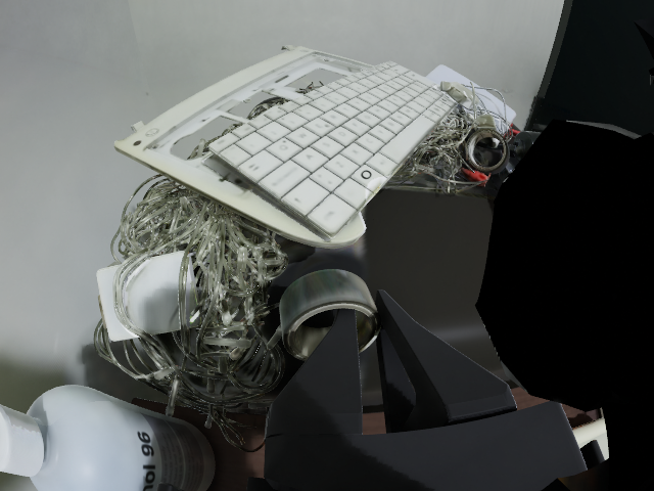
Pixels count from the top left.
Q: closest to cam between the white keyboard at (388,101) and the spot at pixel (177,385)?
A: spot at pixel (177,385)
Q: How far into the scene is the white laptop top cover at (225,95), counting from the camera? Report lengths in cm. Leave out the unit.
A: 21.9
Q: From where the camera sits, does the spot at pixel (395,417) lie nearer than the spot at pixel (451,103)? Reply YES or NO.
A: YES.
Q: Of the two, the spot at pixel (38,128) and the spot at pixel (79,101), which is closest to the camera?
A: spot at pixel (38,128)
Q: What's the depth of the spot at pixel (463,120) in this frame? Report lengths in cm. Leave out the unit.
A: 26.3
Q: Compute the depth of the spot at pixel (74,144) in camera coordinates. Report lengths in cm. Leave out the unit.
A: 25.5
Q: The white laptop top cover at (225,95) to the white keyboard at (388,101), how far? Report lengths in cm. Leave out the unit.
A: 13.8
